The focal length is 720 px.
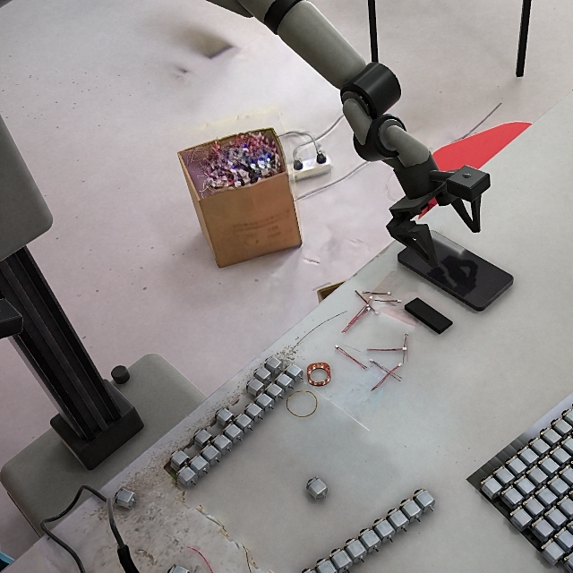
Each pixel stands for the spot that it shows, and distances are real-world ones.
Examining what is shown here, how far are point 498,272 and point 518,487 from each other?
1.110ft

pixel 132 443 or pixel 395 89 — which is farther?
pixel 132 443

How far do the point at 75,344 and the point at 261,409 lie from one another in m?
0.586

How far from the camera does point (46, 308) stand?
132.1 centimetres

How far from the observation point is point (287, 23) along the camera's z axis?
37.47 inches

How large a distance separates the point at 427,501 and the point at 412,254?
40.2 centimetres

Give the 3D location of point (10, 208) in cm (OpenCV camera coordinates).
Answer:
(-39.0, -11.1, 102.2)

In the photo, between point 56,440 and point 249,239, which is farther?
point 249,239

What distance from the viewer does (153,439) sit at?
5.403 feet

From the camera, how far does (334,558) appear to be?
0.798 m

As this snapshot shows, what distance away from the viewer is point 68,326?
1359mm

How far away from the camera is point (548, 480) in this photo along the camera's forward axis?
2.715 ft

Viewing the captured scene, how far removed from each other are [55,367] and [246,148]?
38.91 inches

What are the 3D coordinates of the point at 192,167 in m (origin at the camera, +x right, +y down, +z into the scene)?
(-0.276, -0.350, 2.136)

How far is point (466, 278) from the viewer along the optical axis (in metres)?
1.050

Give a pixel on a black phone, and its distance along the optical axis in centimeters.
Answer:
(463,279), 104.9 centimeters

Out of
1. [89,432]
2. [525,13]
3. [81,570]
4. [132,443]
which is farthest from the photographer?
[525,13]

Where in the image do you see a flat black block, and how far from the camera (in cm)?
[422,309], 102.8 cm

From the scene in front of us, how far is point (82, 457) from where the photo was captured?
1.568 metres

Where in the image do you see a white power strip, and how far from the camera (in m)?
[313, 166], 2.493 m
